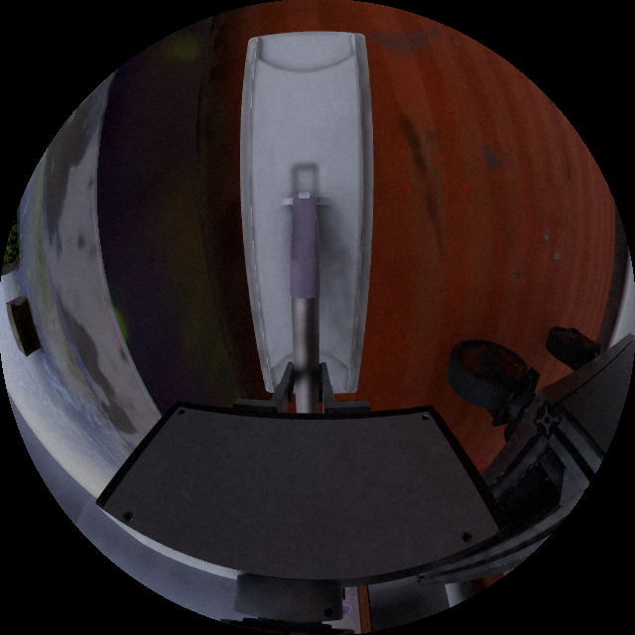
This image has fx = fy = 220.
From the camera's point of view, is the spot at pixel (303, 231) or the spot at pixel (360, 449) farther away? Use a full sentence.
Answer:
Comparing the spot at pixel (303, 231) and the spot at pixel (360, 449), the more distant object is the spot at pixel (303, 231).
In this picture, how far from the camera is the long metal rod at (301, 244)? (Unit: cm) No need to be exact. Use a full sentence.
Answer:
The distance between the lens and the long metal rod at (301, 244) is 15 cm.
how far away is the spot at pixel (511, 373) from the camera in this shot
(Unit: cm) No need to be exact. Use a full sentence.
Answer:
The spot at pixel (511, 373) appears at a camera distance of 21 cm.
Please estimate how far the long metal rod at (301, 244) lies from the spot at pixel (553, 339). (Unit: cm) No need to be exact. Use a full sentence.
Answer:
The segment joining the long metal rod at (301, 244) and the spot at pixel (553, 339) has a length of 61 cm.
